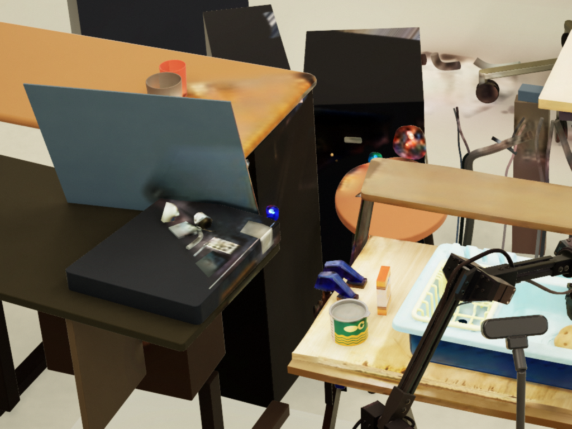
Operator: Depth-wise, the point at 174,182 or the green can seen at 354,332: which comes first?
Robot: The green can seen at 354,332.
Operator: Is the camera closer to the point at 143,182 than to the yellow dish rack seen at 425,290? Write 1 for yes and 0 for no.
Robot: 0
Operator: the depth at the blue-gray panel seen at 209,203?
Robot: 3.26 m.
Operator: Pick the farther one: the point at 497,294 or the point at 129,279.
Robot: The point at 129,279.
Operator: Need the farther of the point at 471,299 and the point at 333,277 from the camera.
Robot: The point at 333,277.
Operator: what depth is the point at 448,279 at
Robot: 2.36 m.
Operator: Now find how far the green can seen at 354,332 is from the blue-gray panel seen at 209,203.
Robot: 0.63 m.
